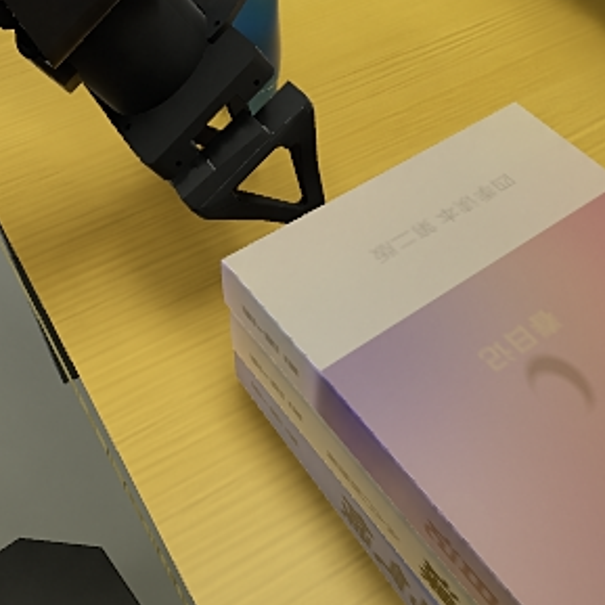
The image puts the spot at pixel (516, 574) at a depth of 25.3cm.
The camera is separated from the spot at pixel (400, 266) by 32.2cm.
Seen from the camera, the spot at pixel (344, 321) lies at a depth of 30.7cm.
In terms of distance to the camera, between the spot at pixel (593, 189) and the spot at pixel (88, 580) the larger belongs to the spot at pixel (88, 580).
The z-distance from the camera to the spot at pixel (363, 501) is 31.9cm.
